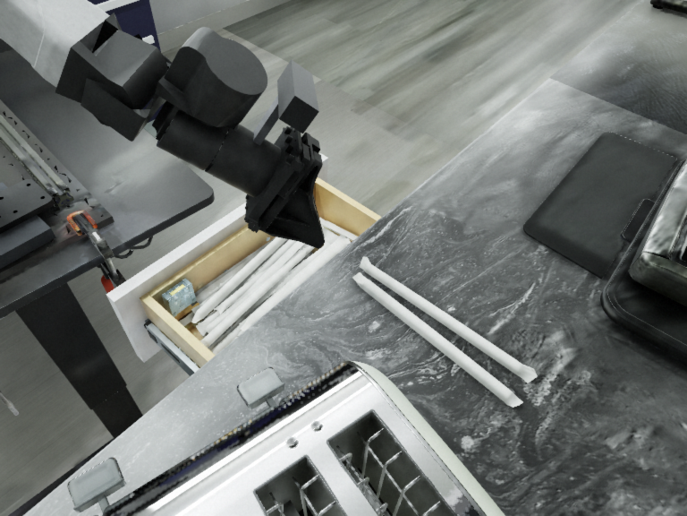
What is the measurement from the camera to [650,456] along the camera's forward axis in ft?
1.639

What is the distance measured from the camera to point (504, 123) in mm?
864

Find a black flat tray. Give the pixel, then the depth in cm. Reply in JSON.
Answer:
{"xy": [595, 239], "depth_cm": 68.7}

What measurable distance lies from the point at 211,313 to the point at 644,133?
779 millimetres

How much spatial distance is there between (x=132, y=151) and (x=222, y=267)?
0.296 m

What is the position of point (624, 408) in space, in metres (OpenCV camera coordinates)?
(0.296, 0.158, 0.532)

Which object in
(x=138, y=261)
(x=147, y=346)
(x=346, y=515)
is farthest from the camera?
(x=138, y=261)

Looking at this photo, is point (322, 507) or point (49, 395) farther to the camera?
point (49, 395)

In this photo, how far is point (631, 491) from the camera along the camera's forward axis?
1.564 ft

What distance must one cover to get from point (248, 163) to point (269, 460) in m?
0.277

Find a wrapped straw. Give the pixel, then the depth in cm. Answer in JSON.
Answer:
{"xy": [475, 368], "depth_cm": 54.2}

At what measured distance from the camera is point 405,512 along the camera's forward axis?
0.369 meters

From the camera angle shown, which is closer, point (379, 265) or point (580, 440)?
point (580, 440)

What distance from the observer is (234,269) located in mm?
780

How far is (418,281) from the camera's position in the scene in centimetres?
62.8

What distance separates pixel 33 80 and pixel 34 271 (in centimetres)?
52.1

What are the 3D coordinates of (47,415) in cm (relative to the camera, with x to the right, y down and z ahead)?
(-80.0, 42.5, 136.9)

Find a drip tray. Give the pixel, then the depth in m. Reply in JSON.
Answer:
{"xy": [665, 241], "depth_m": 0.594}

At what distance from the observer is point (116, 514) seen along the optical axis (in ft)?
0.952

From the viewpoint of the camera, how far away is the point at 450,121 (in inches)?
93.49
